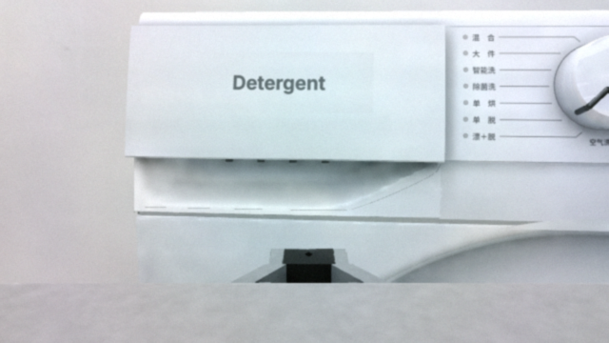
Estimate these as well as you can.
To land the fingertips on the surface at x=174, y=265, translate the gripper 4 inches to the left, 2 inches down and 5 inches forward.
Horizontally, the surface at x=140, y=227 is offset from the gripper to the left.
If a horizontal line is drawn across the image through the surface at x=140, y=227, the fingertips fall below it.
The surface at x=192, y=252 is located 6 inches from the end effector's fingertips.
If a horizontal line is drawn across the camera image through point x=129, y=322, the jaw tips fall above it.
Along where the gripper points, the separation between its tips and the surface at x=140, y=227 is 5 inches.
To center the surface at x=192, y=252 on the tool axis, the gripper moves 3 inches to the left and 2 inches down.
